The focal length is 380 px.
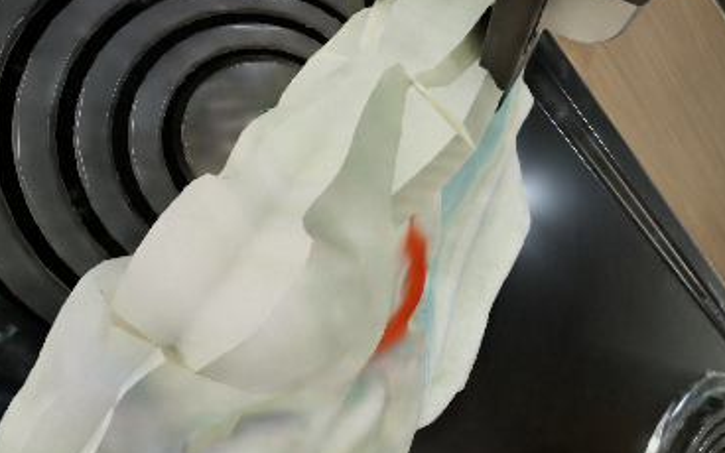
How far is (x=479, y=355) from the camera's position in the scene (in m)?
0.195

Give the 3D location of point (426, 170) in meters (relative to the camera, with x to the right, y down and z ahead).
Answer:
(0.012, -0.010, 0.062)

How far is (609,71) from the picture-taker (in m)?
1.512

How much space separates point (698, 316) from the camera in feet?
0.915

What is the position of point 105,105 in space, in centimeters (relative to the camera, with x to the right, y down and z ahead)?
(-6.9, -3.6, 12.0)

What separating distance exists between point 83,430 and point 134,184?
11.9 cm

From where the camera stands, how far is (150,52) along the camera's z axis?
0.501ft

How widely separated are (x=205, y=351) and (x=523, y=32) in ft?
0.202

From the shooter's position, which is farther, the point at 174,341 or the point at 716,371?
the point at 716,371

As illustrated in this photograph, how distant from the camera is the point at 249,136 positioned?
6.3 centimetres

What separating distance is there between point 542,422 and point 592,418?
0.153 ft

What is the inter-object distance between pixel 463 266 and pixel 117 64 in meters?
0.140

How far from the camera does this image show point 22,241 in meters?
0.120

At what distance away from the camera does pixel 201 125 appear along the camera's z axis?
13.0 cm

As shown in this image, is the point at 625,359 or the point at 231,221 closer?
the point at 231,221

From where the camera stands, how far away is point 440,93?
6.2 centimetres
